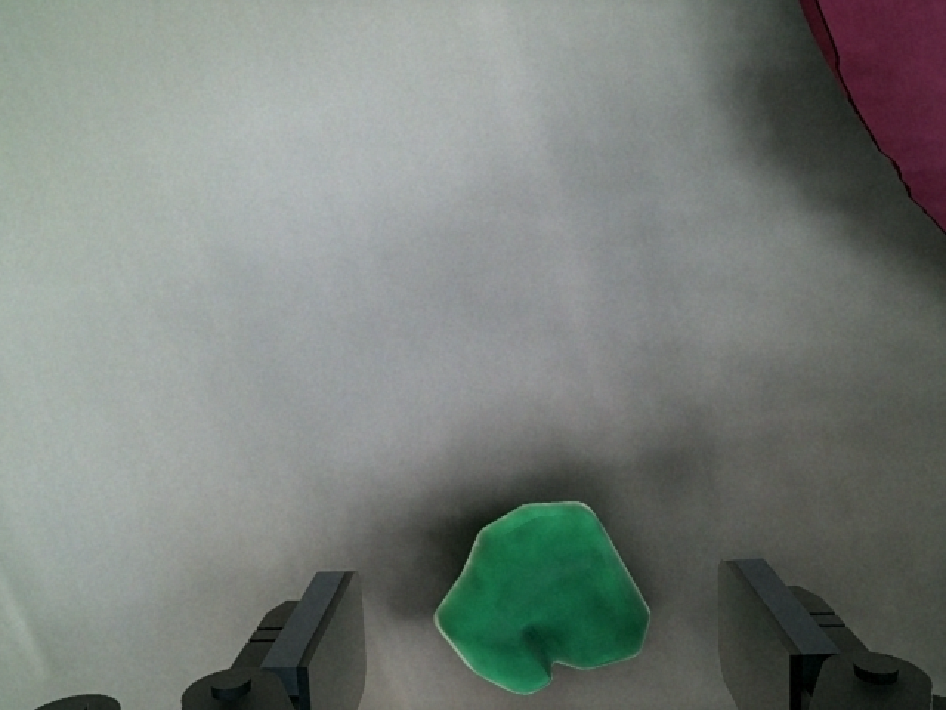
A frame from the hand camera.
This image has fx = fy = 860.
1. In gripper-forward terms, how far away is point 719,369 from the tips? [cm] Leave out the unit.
2.2
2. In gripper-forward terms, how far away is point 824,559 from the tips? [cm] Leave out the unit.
2.1
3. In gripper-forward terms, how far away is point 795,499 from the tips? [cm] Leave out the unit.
2.1
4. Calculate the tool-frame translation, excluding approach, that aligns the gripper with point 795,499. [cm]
5.0 right, 1.6 up
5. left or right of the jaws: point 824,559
right
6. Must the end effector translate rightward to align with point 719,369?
Yes.
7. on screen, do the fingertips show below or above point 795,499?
Below.
